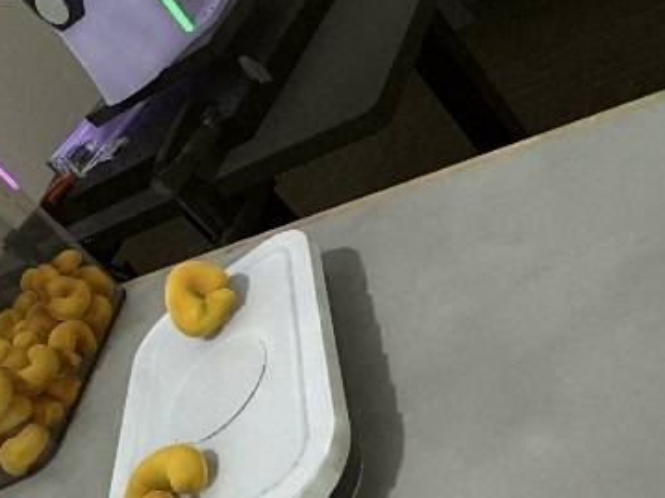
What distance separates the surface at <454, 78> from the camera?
Around 128.2cm
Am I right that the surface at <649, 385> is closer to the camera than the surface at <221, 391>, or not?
Yes
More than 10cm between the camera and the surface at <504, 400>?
Yes
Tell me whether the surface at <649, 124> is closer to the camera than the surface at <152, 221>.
Yes
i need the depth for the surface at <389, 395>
Around 31.2cm
